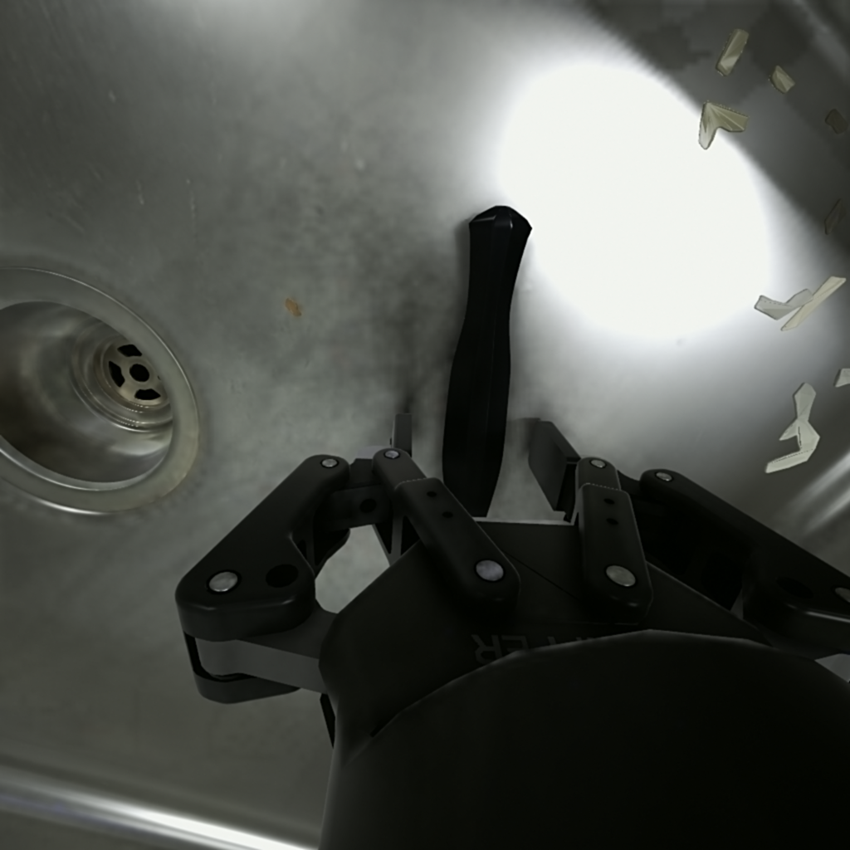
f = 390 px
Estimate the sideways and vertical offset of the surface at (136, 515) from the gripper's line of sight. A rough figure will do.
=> 16 cm left / 4 cm down
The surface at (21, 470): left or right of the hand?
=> left
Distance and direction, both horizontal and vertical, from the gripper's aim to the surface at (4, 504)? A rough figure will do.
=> 22 cm left / 4 cm down
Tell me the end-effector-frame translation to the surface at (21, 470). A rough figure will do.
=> 21 cm left / 2 cm down / 1 cm forward
